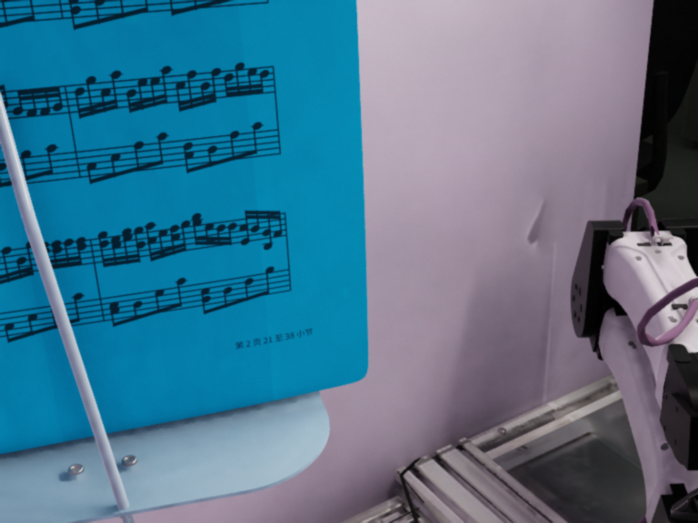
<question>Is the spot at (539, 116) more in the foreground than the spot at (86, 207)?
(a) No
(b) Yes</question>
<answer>(a) No</answer>
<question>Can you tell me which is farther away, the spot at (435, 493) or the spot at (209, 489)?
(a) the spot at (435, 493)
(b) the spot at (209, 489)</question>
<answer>(a) the spot at (435, 493)</answer>
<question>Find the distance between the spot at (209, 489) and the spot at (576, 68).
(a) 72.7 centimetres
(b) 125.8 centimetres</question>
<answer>(a) 72.7 centimetres</answer>
